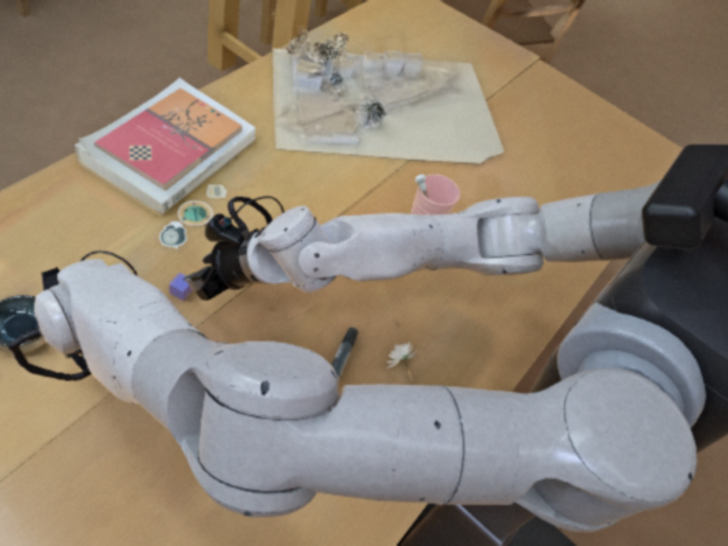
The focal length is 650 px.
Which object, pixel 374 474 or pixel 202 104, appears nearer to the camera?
pixel 374 474

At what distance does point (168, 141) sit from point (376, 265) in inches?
22.73

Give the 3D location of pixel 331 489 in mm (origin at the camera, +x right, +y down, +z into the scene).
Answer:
(-24, 160, 479)

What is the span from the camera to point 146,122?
123.7 centimetres

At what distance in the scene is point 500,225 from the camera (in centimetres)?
93.2

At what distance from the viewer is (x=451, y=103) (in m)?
1.551

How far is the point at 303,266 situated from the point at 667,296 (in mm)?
421

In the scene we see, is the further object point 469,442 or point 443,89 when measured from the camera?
point 443,89

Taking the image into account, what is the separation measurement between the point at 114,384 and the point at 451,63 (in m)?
1.311

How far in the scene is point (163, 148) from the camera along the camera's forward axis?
1.205 m

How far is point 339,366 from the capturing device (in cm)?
104.1

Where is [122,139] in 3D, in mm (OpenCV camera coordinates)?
(-452, -249, 1196)

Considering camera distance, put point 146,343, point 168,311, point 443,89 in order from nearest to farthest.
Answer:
point 146,343, point 168,311, point 443,89

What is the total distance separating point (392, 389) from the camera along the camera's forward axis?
0.508 m

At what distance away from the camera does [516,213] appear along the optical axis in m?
0.930

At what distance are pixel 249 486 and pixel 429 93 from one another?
124.9cm

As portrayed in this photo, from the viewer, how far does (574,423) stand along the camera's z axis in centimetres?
51.2
